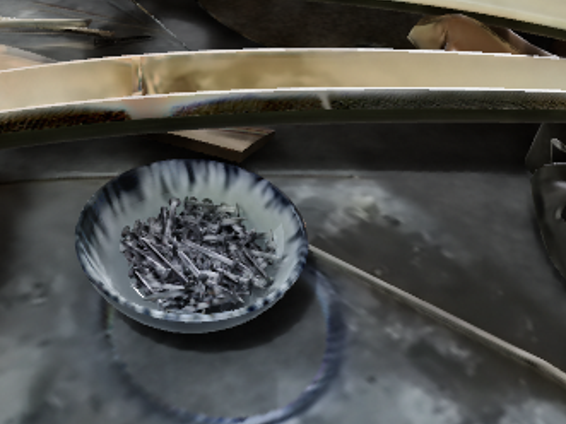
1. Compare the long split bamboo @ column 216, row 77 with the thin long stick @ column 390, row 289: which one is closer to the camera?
Going with the thin long stick.
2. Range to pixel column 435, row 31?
About 38.2 cm from the camera.
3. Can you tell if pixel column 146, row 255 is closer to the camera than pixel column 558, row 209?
Yes
